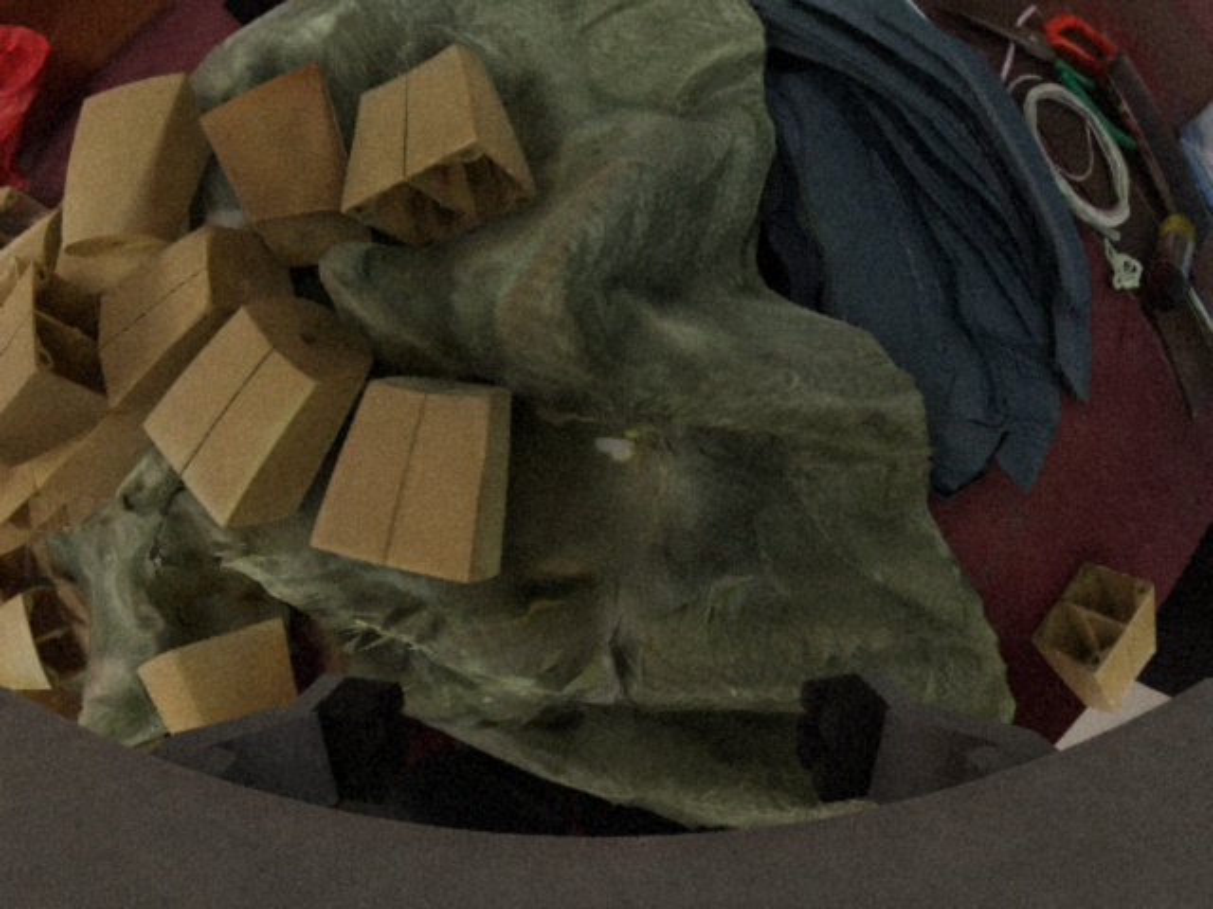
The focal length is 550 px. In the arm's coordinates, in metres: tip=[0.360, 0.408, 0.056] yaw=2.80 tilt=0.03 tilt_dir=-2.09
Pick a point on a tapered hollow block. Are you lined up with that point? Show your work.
Tapered hollow block: at (421, 129)
Where the gripper would land: (602, 568)
Error right in the picture ≈ -0.059 m
Error up in the picture ≈ 0.155 m
Picture right, in the arm's axes = (cos(yaw), sin(yaw)) = (cos(2.80), sin(2.80)) = (-0.942, 0.335)
Picture up, in the arm's axes = (-sin(yaw), cos(yaw)) = (-0.335, -0.942)
Move = error right × picture right + error up × picture up = -0.059 × (-0.942, 0.335) + 0.155 × (-0.335, -0.942) = (0.004, -0.166) m
New position = tip + move = (0.360, 0.408) + (0.004, -0.166) = (0.364, 0.242) m
Length of the move = √(0.004² + (-0.166)²) = 0.166 m
Lined up (within 0.02 m)? 0.166 ≥ 0.02, so no
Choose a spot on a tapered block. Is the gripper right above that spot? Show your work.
Tapered block: at (412, 502)
Where the gripper would land: (602, 568)
Error right in the picture ≈ -0.058 m
Error up in the picture ≈ 0.031 m
Picture right, in the arm's axes = (cos(yaw), sin(yaw)) = (cos(2.80), sin(2.80)) = (-0.942, 0.335)
Picture up, in the arm's axes = (-sin(yaw), cos(yaw)) = (-0.335, -0.942)
Move = error right × picture right + error up × picture up = -0.058 × (-0.942, 0.335) + 0.031 × (-0.335, -0.942) = (0.044, -0.049) m
New position = tip + move = (0.360, 0.408) + (0.044, -0.049) = (0.404, 0.359) m
Length of the move = √(0.044² + (-0.049)²) = 0.066 m
Lined up (within 0.02 m)? 0.066 ≥ 0.02, so no
